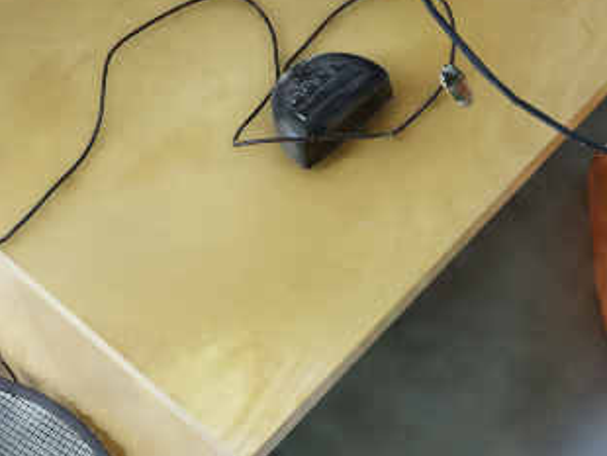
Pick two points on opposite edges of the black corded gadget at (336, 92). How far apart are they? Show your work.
True size ≈ 9.9 cm
Endpoints: (270, 97), (393, 89)
Size in the image = √((393 − 270)² + (97 − 89)²) = 123 px
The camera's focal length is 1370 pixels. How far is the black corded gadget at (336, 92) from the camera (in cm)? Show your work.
Depth = focal length × true size / size in the image = 1370 × 9.9 / 123 = 110.3 cm
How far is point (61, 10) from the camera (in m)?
1.207
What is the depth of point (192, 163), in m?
1.096
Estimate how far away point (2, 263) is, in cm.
109.3
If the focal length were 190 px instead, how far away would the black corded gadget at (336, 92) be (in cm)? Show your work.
Depth = focal length × true size / size in the image = 190 × 9.9 / 123 = 15.3 cm
